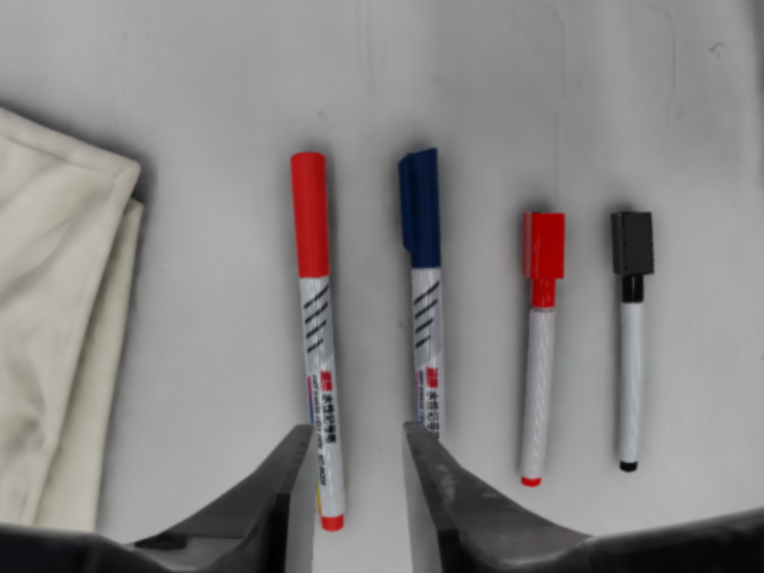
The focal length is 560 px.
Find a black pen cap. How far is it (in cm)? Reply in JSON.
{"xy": [632, 259], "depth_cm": 18.6}
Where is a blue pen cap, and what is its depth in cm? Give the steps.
Location: (422, 212)
Endpoints: (417, 151), (421, 267)
Span in pixels = √((421 − 417)² + (267 − 151)²) = 116 px
Physical span ≈ 3.9 cm
Distance from the camera = focal length × physical span / span in pixels = 560 × 3.9 / 116 = 18.8 cm
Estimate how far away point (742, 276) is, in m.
0.20
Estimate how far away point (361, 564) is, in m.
0.23
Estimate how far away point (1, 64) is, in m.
0.18
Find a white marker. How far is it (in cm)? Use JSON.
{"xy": [637, 337], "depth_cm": 19.5}
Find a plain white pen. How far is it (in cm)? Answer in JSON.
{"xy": [539, 422], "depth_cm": 20.1}
